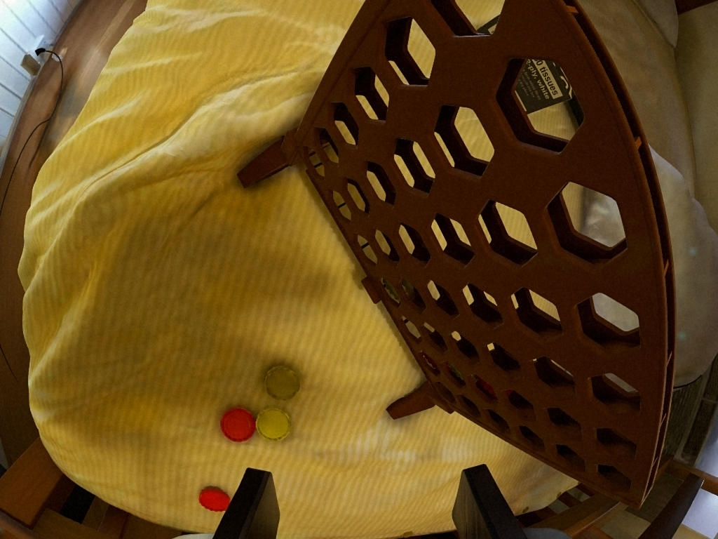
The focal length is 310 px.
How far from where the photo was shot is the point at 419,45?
0.901 ft

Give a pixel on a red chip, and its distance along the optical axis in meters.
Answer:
(238,429), 0.238 meters

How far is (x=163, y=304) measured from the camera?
0.21 metres

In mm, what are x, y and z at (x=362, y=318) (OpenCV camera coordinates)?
(3, 44, 278)

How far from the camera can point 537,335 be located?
0.369ft

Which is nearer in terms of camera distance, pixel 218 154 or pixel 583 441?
pixel 583 441

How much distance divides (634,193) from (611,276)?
0.03 metres

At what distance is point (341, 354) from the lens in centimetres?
27.7

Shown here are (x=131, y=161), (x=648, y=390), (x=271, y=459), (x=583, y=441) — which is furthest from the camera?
(x=271, y=459)

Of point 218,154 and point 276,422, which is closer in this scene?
point 218,154

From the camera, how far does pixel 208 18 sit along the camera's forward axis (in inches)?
7.26

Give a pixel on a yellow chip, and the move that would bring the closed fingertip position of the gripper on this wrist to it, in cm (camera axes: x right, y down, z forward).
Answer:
(289,385), offset (-6.4, 4.0, 18.5)

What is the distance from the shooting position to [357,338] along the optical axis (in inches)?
11.03

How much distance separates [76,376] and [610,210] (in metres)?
0.66

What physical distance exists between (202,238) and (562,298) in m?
0.23

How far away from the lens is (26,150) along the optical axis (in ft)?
2.20

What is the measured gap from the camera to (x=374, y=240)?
198 mm

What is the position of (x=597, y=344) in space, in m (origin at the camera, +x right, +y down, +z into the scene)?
(0.083, 0.026, 0.085)

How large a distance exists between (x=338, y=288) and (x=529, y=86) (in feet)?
0.96
